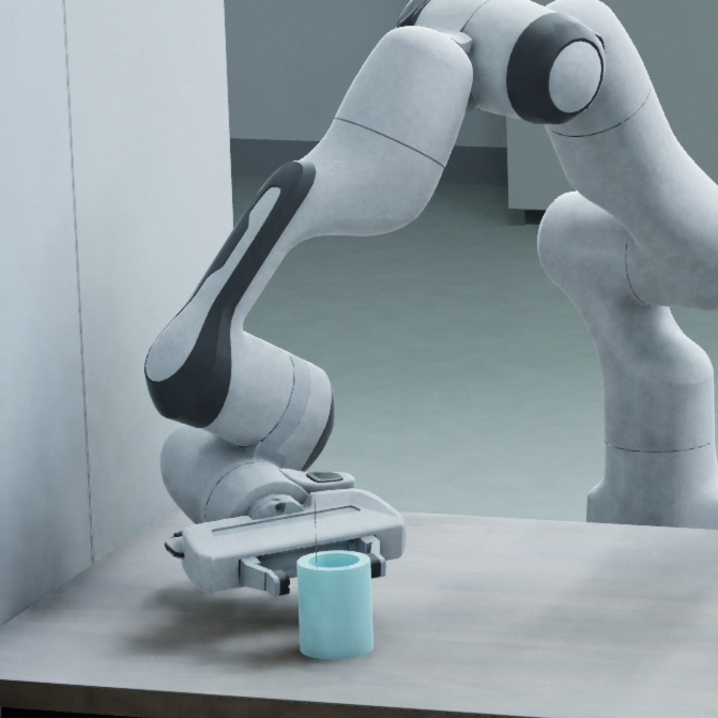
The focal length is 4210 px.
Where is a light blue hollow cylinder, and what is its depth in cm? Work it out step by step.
Position in the image: (327, 619)
Edge pixels: (333, 551), (337, 658)
Apparent size = sqrt((337 - 333)^2 + (658 - 551)^2) = 107 px
Actual size ≈ 9.8 cm
Depth = focal length * actual size / apparent size = 4210 * 9.8 / 107 = 385.6 cm
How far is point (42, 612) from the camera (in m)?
3.786
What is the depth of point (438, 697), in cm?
352.7
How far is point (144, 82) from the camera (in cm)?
402.8
